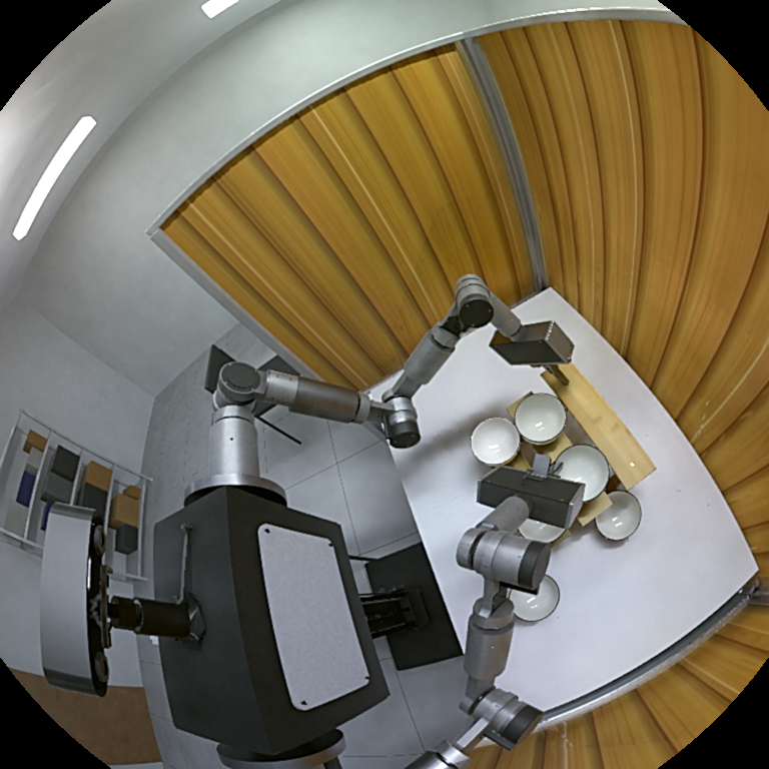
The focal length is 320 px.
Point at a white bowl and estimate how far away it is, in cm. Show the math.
Location: (501, 433)
Edges: (495, 417), (495, 465)
Size in the image = 465 - 417 = 48 px
Physical size ≈ 11.2 cm
Distance = focal length * physical size / size in the image = 320 * 11.2 / 48 = 74.7 cm
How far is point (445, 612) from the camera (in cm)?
99.1
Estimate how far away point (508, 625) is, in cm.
29.9
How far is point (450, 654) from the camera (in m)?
0.888
